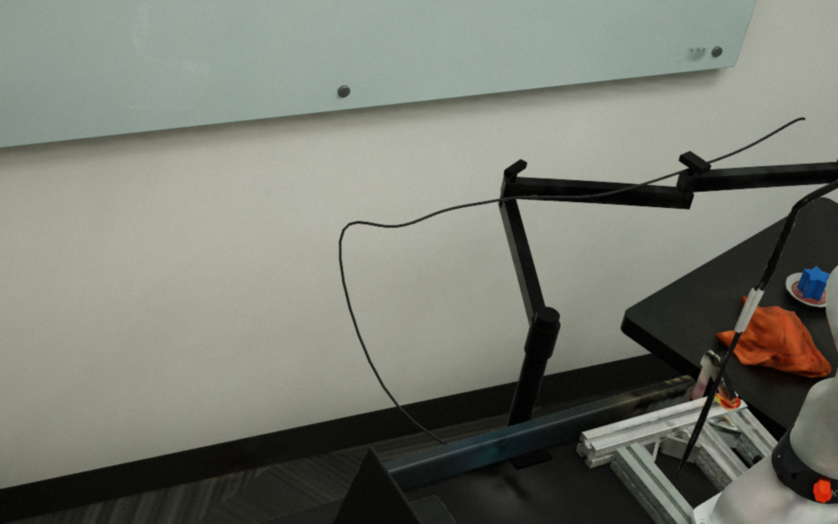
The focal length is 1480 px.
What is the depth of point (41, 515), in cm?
292.8
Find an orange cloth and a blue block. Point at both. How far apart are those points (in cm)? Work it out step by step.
Orange cloth: pixel (770, 325), depth ≈ 233.5 cm
Blue block: pixel (811, 284), depth ≈ 241.6 cm
Difference across the image ≈ 10.7 cm
Depth difference = 241.6 − 233.5 = 8.1 cm
Total distance = √(difference across the image² + depth difference²) = √(10.7² + 8.1²) = 13.4 cm
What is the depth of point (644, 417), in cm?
214.5
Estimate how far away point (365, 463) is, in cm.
173.7
